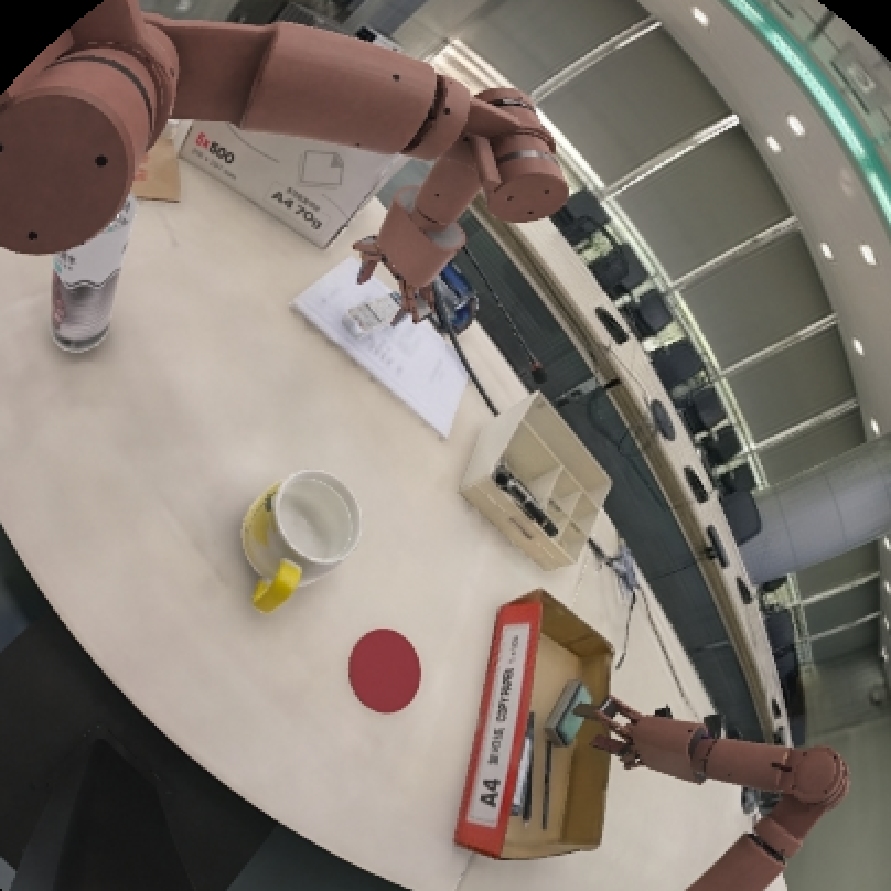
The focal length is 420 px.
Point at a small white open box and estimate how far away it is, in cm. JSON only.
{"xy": [532, 437], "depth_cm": 61.4}
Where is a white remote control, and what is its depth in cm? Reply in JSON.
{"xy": [362, 316], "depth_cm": 54.2}
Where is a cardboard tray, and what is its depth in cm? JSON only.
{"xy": [545, 638], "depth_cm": 60.7}
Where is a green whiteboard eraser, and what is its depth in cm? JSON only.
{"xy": [565, 731], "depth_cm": 51.1}
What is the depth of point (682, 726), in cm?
35.9
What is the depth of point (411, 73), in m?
0.139
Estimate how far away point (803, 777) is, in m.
0.225
